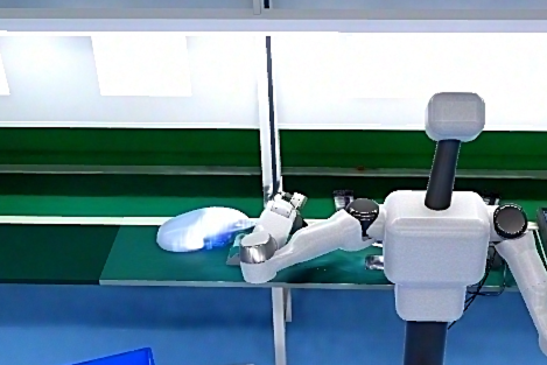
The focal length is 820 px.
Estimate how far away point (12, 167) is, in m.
3.259
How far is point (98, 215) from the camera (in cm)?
298.9
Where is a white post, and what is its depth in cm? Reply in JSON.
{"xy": [273, 142], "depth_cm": 271.3}
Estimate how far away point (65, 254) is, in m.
2.786
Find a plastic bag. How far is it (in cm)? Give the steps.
Position in the image: (197, 234)
Edges: (203, 208), (208, 249)
Apparent size = √((208 - 203)² + (249 - 208)²) = 41 px
Actual size ≈ 14.8 cm
Distance = focal length × actual size / apparent size = 820 × 14.8 / 41 = 296.0 cm
